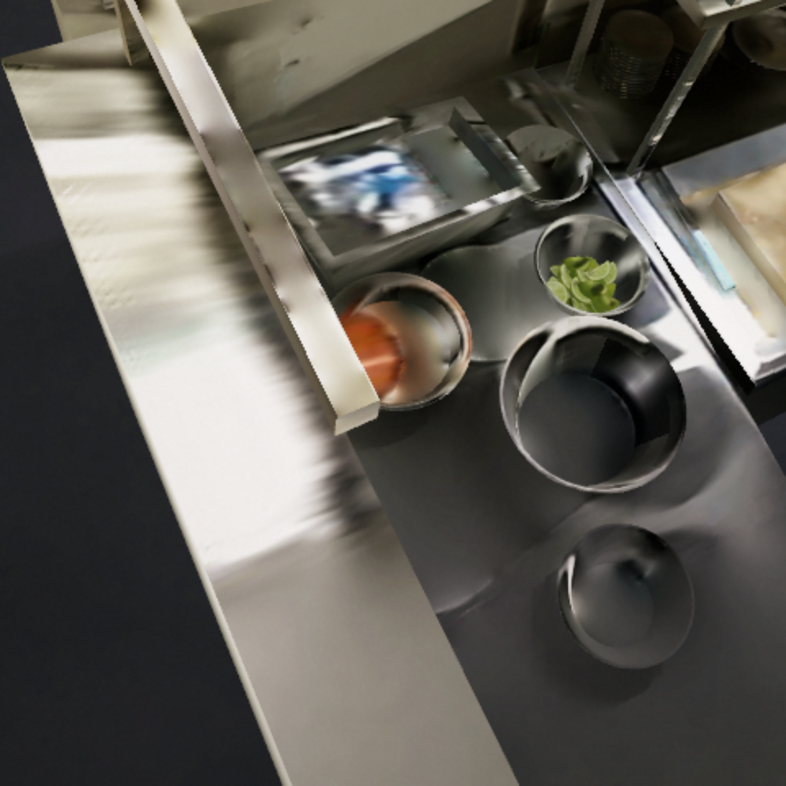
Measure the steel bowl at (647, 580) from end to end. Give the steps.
Real size ≈ 19.8 cm
Edge pixels: (573, 543), (677, 648)
Size in pixels = √((677 − 573)² + (648 − 543)²) = 148 px
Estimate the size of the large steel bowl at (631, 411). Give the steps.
Real size ≈ 28.5 cm
Edge pixels: (501, 404), (686, 404)
Size in pixels = 686 − 501 = 185 px
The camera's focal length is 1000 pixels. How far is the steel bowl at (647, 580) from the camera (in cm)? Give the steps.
Depth = focal length × real size ÷ size in pixels = 1000 × 19.8 ÷ 148 = 133.8 cm
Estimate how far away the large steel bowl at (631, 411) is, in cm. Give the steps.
Depth = focal length × real size ÷ size in pixels = 1000 × 28.5 ÷ 185 = 154.1 cm
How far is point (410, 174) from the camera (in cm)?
171.9
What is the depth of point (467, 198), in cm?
171.0
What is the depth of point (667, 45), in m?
1.90
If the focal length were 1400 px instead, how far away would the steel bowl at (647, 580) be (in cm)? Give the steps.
Depth = focal length × real size ÷ size in pixels = 1400 × 19.8 ÷ 148 = 187.3 cm
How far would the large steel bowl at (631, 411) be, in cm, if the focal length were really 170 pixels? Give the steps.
Depth = focal length × real size ÷ size in pixels = 170 × 28.5 ÷ 185 = 26.2 cm
